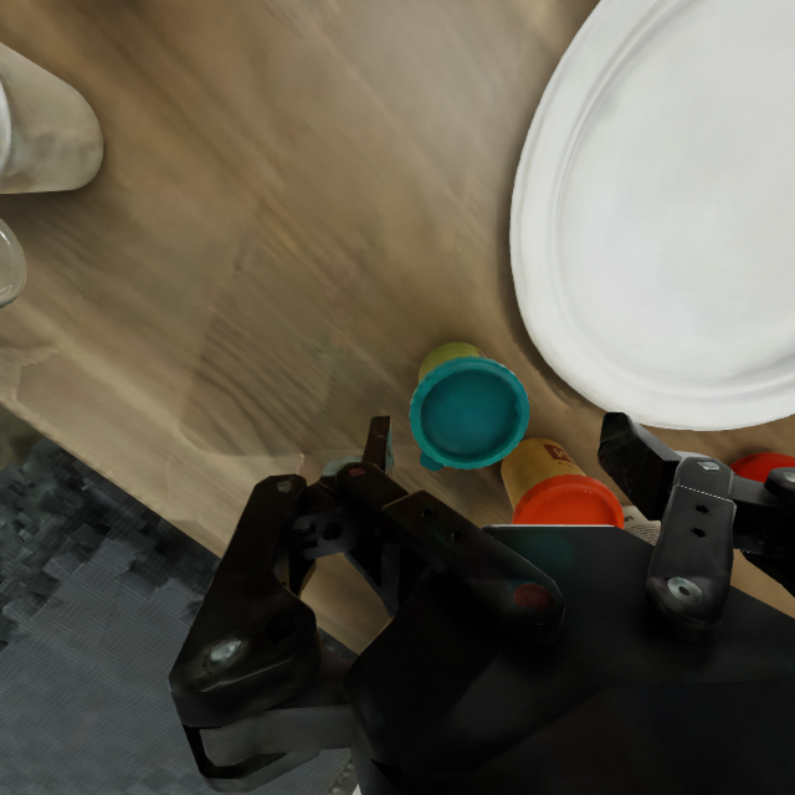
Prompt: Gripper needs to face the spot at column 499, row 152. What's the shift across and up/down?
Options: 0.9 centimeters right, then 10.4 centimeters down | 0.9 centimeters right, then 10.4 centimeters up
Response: 0.9 centimeters right, then 10.4 centimeters up

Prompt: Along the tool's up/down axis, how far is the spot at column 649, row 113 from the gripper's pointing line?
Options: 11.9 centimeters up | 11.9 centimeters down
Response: 11.9 centimeters up

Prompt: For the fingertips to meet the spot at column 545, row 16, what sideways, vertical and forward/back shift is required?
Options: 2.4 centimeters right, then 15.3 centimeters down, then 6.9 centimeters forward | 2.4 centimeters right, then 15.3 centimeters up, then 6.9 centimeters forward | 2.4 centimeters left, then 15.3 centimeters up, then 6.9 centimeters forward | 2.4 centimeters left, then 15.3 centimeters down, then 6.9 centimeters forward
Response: 2.4 centimeters right, then 15.3 centimeters up, then 6.9 centimeters forward

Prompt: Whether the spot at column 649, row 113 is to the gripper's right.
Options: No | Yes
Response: Yes

